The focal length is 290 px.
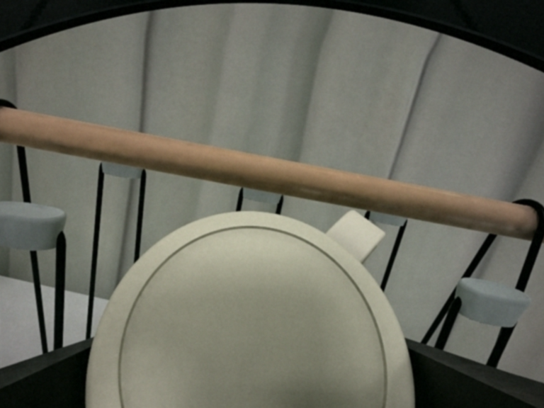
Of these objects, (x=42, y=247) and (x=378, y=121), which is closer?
(x=42, y=247)

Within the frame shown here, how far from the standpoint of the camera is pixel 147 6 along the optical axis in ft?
0.046

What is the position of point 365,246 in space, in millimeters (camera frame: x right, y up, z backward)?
(31, -14, -100)

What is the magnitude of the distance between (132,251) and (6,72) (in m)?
0.197

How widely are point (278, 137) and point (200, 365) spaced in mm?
213

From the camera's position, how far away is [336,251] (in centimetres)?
9.4

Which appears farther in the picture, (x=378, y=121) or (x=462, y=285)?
(x=378, y=121)

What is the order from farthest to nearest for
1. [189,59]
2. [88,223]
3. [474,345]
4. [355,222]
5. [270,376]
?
[474,345], [88,223], [189,59], [355,222], [270,376]

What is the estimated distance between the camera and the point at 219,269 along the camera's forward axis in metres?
0.085

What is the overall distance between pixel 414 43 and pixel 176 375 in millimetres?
271

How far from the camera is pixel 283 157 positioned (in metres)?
0.260

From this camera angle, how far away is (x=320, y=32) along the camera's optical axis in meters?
0.237

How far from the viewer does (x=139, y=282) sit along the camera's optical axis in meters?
0.077

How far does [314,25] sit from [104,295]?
1.056 feet

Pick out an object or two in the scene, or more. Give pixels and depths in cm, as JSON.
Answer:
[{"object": "black wire cup rack", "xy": [0, 217], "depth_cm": 8.2}]

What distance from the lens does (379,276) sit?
27.9 centimetres

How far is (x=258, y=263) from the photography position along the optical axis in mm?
88

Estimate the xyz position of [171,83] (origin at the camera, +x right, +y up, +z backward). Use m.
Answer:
(-0.087, 0.104, -0.245)
